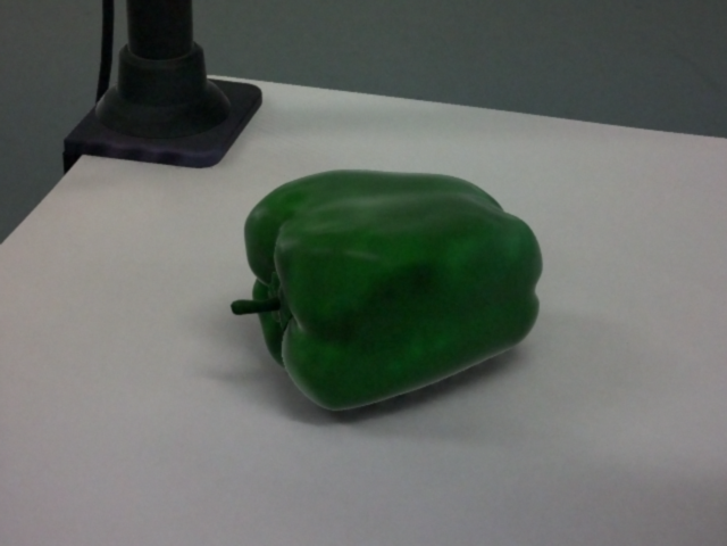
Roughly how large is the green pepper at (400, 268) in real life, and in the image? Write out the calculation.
Physical span ≈ 9.3 cm
Endpoints: (257, 317), (529, 226)
Apparent span = √((529 − 257)² + (317 − 226)²) = 287 px
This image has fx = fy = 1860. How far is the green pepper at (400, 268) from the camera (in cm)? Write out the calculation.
Depth = focal length × physical span ÷ apparent span = 1860 × 9.3 ÷ 287 = 60.3 cm
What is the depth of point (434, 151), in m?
0.765
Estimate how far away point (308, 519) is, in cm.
55.1
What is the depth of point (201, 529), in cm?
54.7
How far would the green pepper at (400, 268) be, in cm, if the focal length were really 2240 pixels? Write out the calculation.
Depth = focal length × physical span ÷ apparent span = 2240 × 9.3 ÷ 287 = 72.6 cm
